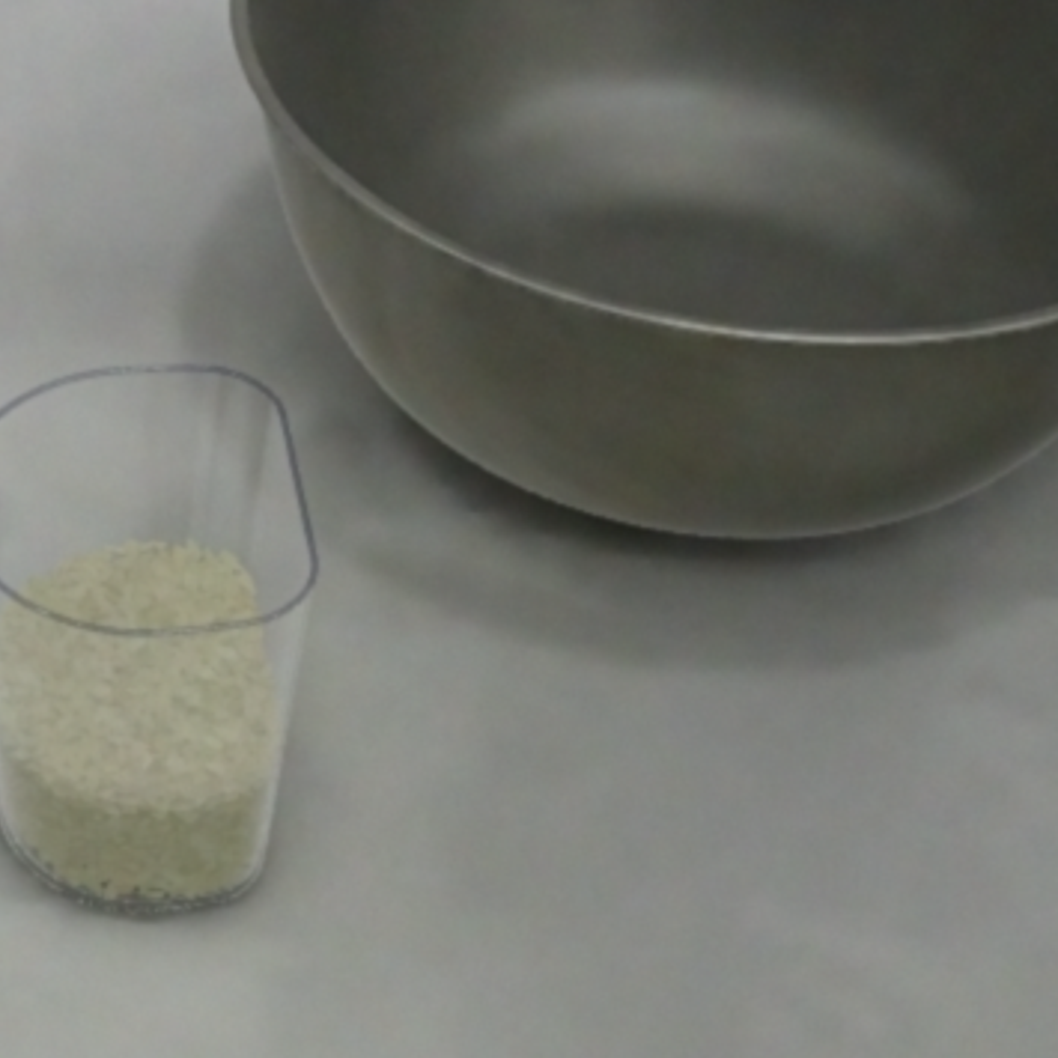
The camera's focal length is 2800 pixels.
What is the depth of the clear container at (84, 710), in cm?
51.8
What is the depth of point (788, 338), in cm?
50.3
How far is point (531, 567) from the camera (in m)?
0.591
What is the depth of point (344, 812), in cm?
54.0
